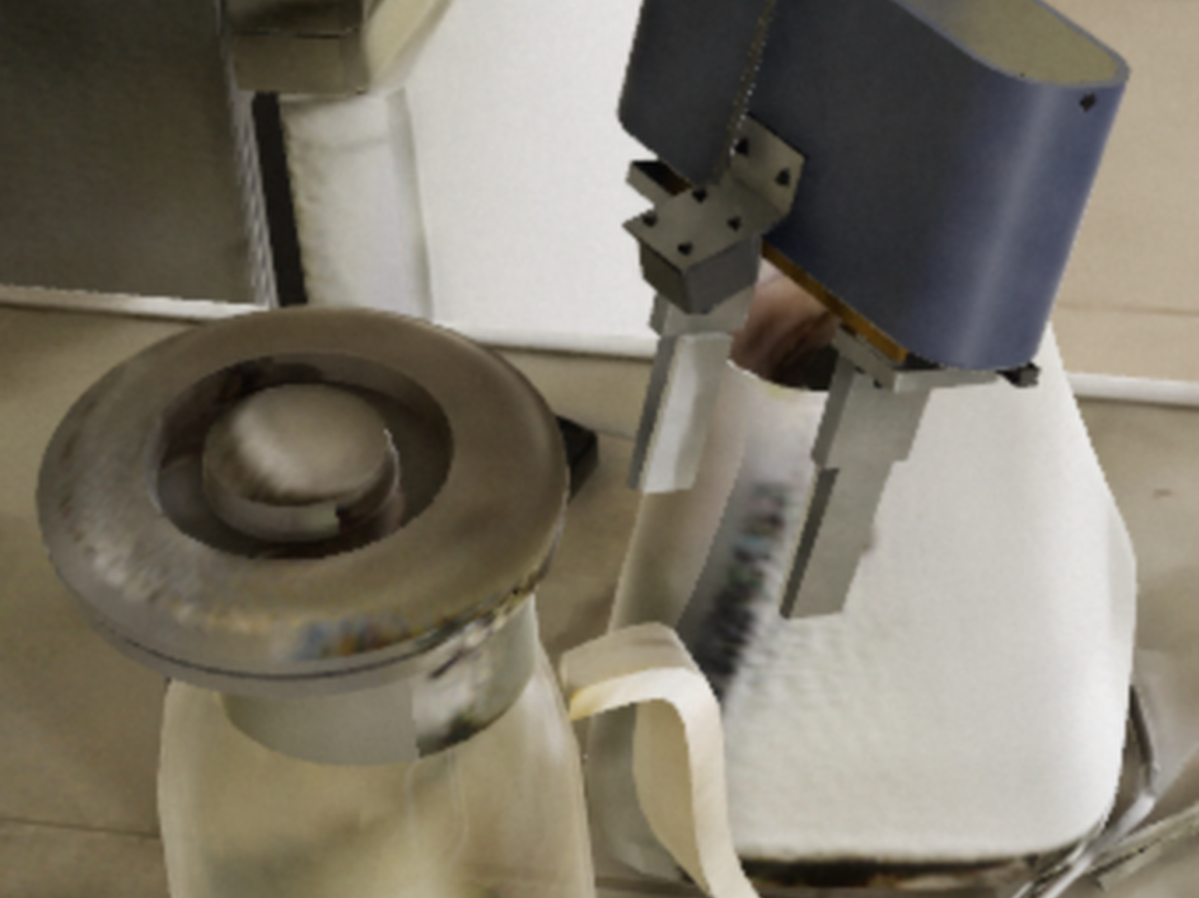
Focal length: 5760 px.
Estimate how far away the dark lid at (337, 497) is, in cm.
146.7
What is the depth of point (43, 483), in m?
1.486
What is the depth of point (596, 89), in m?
2.247
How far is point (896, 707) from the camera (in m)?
1.662
